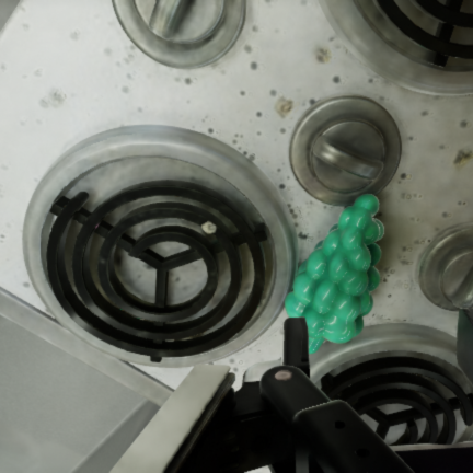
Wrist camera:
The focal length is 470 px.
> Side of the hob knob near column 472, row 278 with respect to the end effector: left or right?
The hob knob near column 472, row 278? right.
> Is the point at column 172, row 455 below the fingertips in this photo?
Yes.
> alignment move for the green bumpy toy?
5 mm left and 15 mm up to line up with the green bumpy toy.
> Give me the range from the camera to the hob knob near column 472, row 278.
I'd estimate 240 mm.
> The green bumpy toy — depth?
Roughly 217 mm.
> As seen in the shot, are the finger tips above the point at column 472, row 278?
No.
